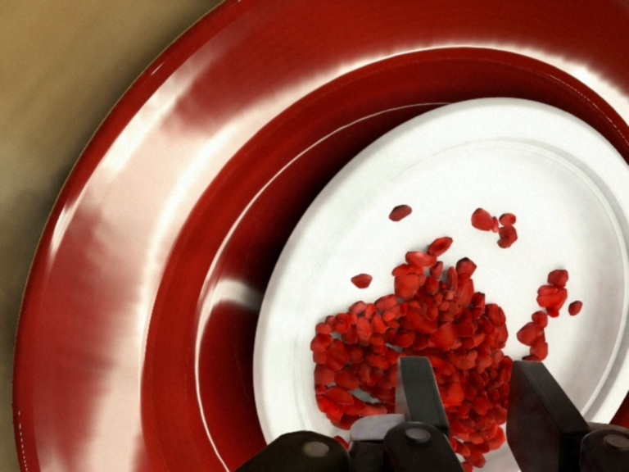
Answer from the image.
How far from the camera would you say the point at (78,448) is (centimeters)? 17.6
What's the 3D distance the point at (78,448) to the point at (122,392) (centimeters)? 1.8
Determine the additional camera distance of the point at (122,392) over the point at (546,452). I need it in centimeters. 4.8
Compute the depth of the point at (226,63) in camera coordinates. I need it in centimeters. 16.3
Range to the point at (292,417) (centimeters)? 20.0
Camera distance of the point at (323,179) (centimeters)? 20.2
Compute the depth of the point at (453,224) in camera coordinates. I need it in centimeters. 21.8
